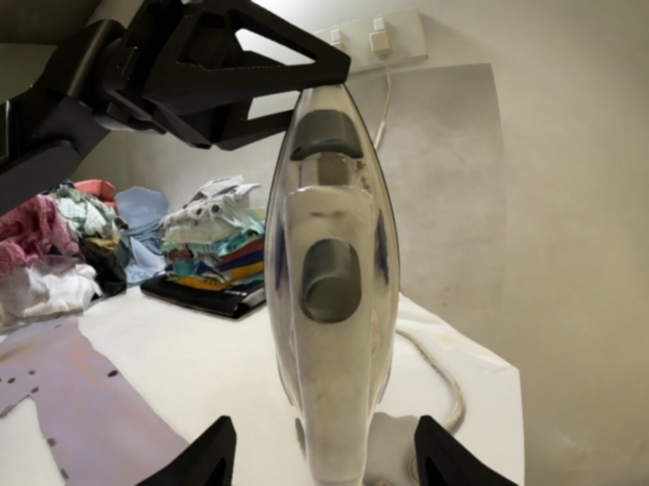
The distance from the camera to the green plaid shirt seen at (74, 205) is 51.5 centimeters.
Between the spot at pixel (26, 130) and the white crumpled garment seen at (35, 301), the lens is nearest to the spot at pixel (26, 130).
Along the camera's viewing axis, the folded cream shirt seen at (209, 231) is 47.4 centimeters out.
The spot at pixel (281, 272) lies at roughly 14.2 centimeters from the camera.
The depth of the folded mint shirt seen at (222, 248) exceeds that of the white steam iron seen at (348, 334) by 38.6 centimeters.
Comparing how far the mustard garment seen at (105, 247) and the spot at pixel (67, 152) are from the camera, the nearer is the spot at pixel (67, 152).
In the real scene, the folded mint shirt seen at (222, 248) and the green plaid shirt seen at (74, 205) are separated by 44.9 centimeters, point to point.
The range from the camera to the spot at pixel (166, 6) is 8.8 centimeters.
